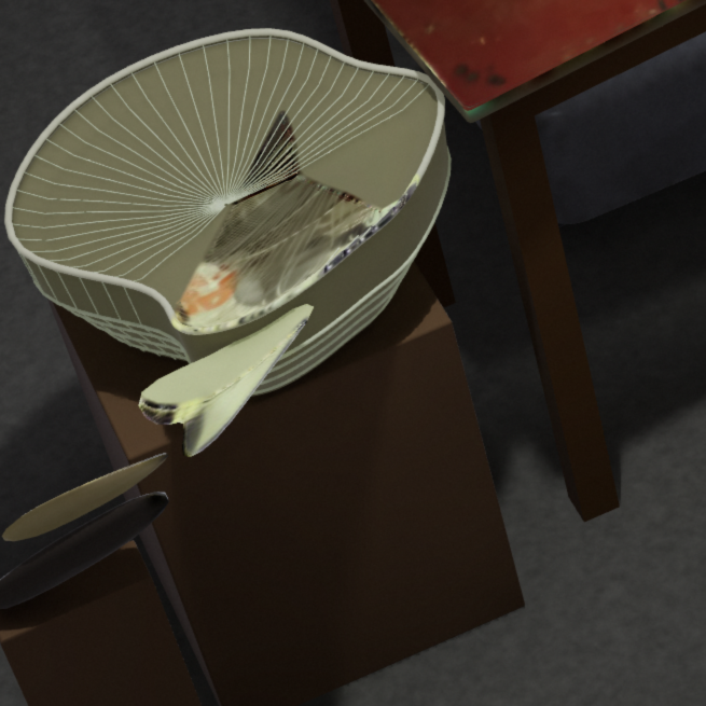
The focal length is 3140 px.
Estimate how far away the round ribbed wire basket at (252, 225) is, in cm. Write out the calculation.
Actual span ~ 46.1 cm
Edges: (87, 321), (400, 68)
Apparent span = sqrt((400 - 87)**2 + (321 - 68)**2) = 402 px
Depth = focal length * actual span / apparent span = 3140 * 46.1 / 402 = 360.1 cm
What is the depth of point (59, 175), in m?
3.618
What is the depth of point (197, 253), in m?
3.505
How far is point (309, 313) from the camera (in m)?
3.363
